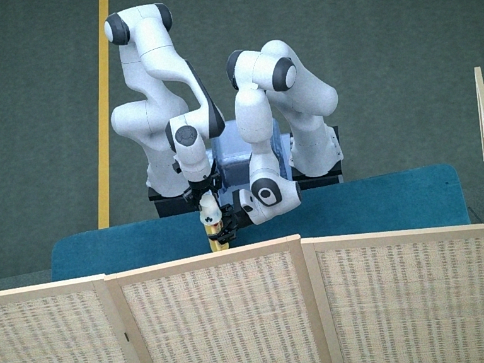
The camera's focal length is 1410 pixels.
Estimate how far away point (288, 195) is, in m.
4.451
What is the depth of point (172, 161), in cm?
473.1
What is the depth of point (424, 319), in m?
3.616
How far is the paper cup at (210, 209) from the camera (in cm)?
473.0
